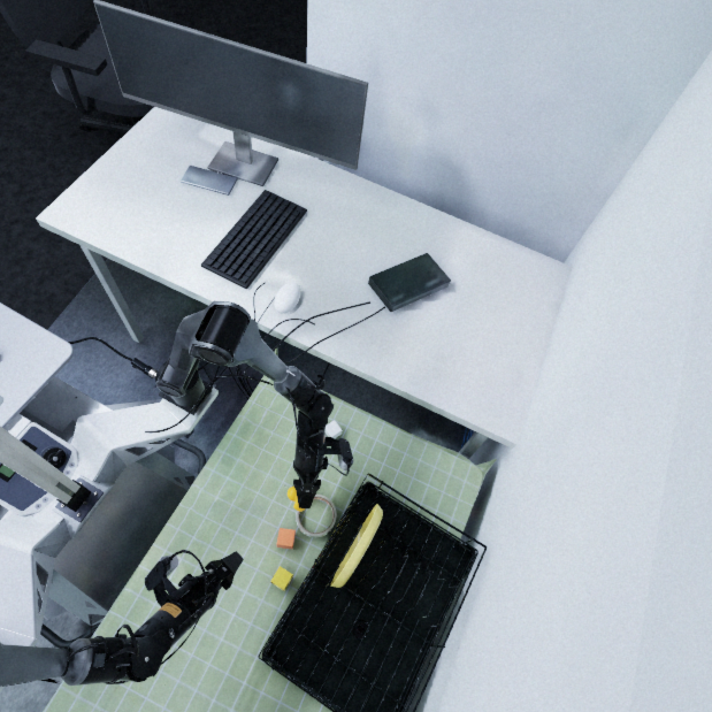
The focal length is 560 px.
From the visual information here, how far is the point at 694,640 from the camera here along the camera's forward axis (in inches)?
17.78

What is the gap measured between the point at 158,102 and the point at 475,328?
1.092 m

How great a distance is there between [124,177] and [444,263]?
961 millimetres

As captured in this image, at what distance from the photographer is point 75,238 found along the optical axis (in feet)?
4.970

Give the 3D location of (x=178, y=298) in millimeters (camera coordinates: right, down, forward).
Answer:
(-724, -239, 2294)

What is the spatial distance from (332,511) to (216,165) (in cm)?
105.8

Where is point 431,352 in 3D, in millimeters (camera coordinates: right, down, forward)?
(197, -11, 1448)

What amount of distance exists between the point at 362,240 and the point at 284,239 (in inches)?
8.77

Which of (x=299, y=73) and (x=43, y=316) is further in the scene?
(x=43, y=316)

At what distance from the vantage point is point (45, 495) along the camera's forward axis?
4.029 ft

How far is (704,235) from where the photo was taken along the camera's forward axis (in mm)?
761

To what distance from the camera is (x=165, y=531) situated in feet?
4.132

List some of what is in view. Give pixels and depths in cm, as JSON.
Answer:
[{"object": "yellow plate", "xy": [339, 576], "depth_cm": 110.4}, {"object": "phone", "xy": [191, 174], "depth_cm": 163.3}, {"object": "keyboard", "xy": [239, 244], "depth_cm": 153.0}, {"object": "black box", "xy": [412, 281], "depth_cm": 150.4}, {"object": "screen", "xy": [334, 131], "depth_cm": 144.2}]

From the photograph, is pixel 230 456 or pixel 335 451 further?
pixel 230 456

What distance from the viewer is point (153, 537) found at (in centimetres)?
171.3

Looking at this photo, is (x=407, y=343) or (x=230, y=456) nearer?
(x=230, y=456)

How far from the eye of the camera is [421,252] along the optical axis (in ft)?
5.224

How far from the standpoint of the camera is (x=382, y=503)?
1316mm
